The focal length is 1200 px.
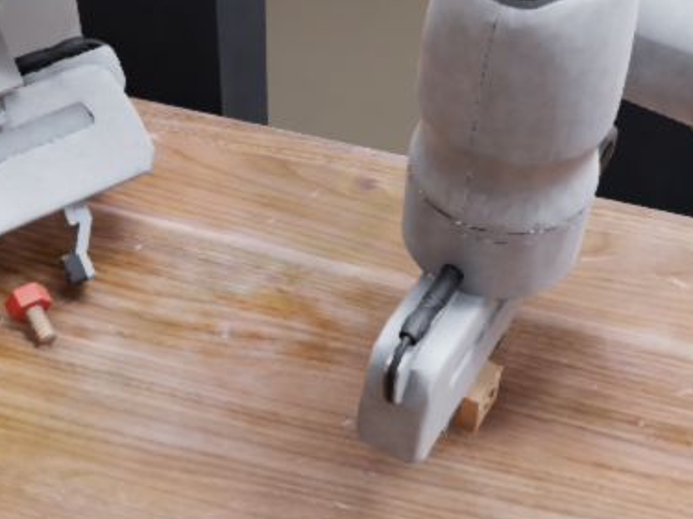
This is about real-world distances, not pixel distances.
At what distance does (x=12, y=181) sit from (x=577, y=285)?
13.79 inches

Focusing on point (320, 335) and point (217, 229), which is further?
point (217, 229)

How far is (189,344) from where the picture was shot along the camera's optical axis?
28.18 inches

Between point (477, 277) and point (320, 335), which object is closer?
point (477, 277)

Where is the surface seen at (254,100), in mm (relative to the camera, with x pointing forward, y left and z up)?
(1278, 99, 170)

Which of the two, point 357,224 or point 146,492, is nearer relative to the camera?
point 146,492

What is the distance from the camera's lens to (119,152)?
71.4 cm

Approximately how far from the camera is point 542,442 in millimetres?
678

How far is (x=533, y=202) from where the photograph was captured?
52.5 cm

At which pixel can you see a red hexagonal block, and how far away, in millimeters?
(28, 309), 709 millimeters

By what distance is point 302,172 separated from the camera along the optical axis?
81.8cm

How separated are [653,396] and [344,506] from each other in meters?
0.20

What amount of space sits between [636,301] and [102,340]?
0.33 metres

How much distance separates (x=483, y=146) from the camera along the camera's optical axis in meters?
0.50

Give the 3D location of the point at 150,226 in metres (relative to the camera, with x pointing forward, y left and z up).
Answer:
(0.780, 0.128, 0.022)

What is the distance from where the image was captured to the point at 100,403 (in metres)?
0.69

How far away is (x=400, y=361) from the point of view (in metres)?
0.54

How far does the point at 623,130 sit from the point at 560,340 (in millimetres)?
385
